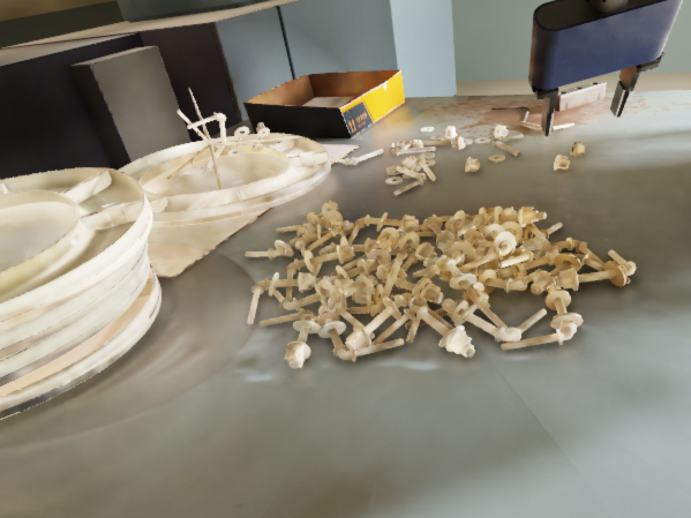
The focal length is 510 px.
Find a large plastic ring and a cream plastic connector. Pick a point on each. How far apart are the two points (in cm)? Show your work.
Large plastic ring: pixel (72, 247), depth ≈ 51.7 cm
Cream plastic connector: pixel (357, 343), depth ≈ 48.8 cm
Difference in the image plane ≈ 30.7 cm
Depth difference = 51.7 − 48.8 = 2.9 cm
Distance = √(difference in the image plane² + depth difference²) = √(30.7² + 2.9²) = 30.8 cm
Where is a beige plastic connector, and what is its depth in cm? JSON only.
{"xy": [309, 282], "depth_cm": 59.1}
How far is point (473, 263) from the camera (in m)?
0.542
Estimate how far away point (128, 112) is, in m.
1.831
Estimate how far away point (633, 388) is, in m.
0.410
